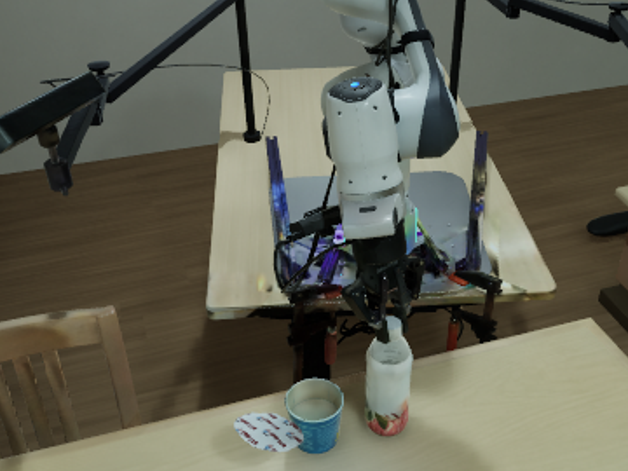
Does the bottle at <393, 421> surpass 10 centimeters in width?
Nope

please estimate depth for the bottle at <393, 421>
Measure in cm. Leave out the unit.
112.5

